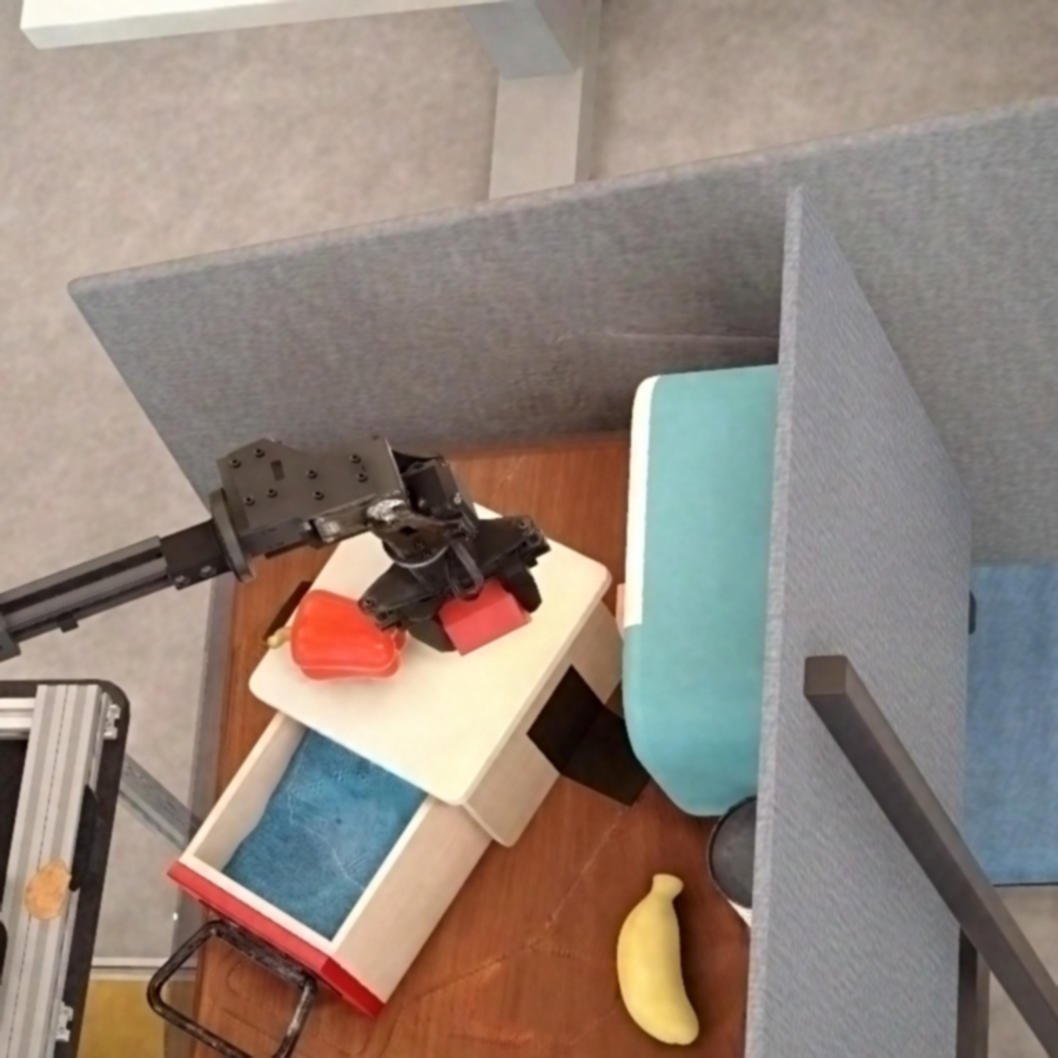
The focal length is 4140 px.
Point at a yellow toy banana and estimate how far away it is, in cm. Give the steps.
Position in the image: (652, 945)
Endpoints: (646, 897), (662, 1041)
Span in pixels = √((662 − 646)² + (1041 − 897)²) = 145 px
True span ≈ 8.0 cm
Depth = focal length × true span / span in pixels = 4140 × 8.0 / 145 = 228.4 cm
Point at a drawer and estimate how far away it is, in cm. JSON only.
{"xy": [251, 926], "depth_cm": 222.8}
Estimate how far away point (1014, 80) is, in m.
3.17
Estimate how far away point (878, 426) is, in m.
2.20
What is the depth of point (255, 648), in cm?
239.6
